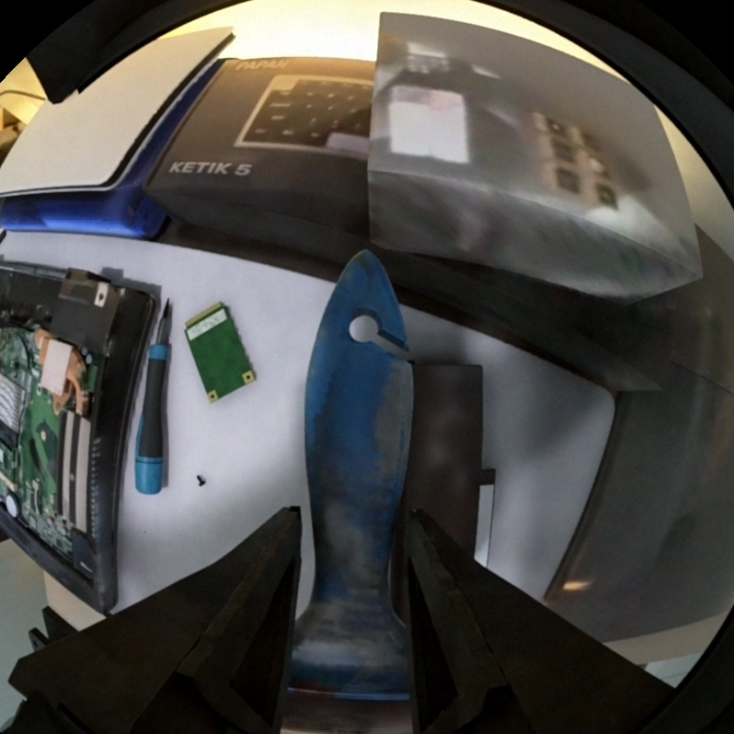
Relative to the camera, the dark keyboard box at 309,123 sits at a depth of 14.6 cm.
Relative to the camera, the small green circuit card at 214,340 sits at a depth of 17.6 cm.
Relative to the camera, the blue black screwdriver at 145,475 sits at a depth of 15.6 cm.
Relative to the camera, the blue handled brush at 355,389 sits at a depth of 8.4 cm.
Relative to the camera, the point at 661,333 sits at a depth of 13.2 cm.
